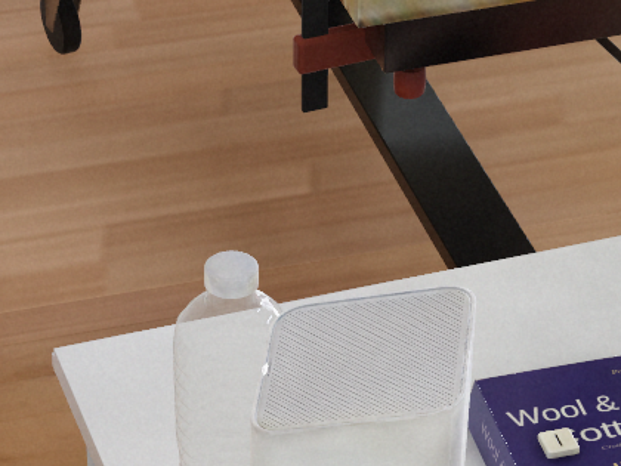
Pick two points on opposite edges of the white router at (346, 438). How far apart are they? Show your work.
Actual span ≈ 10.2 cm
Endpoints: (250, 437), (465, 440)
Span in pixels = √((465 - 250)² + (440 - 437)²) = 215 px
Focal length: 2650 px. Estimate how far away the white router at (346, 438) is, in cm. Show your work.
Depth = focal length · actual span / span in pixels = 2650 · 10.2 / 215 = 125.7 cm
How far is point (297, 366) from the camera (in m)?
1.290
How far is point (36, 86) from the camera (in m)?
2.984
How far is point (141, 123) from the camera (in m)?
2.933
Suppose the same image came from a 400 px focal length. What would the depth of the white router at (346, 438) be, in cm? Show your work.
Depth = focal length · actual span / span in pixels = 400 · 10.2 / 215 = 19.0 cm
